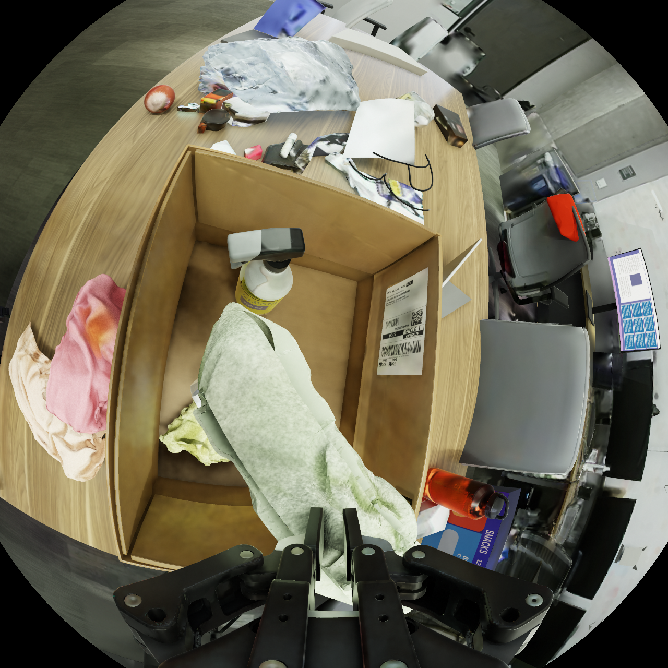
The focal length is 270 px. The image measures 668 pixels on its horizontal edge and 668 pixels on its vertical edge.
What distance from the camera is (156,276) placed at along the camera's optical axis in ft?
0.831

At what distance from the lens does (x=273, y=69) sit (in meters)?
0.360

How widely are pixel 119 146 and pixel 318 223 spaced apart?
0.570 m

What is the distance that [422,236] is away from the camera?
1.194ft

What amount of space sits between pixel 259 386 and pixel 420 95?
1.465 meters

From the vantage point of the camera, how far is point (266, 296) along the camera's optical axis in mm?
372

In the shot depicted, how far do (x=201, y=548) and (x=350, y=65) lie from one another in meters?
1.263

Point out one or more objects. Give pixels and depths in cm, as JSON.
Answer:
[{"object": "crumpled plastic bag", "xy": [266, 65], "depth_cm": 35.3}, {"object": "white paper sheet", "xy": [394, 130], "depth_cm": 56.8}, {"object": "long off-white block", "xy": [345, 40], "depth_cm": 69.8}, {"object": "red ball", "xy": [163, 93], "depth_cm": 37.2}]

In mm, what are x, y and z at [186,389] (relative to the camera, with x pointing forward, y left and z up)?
(427, 263, -99)

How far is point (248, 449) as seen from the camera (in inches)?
5.75

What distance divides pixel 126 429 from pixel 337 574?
0.235m

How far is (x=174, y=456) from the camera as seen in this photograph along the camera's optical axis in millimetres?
397

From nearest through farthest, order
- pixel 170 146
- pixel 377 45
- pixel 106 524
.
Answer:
pixel 106 524 < pixel 170 146 < pixel 377 45

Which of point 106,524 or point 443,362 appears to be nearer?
point 106,524

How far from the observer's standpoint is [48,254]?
0.318 m

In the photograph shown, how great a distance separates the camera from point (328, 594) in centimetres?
11.8

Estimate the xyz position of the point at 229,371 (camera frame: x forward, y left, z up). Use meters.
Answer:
(0.159, 0.065, -0.023)

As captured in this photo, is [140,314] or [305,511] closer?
[305,511]
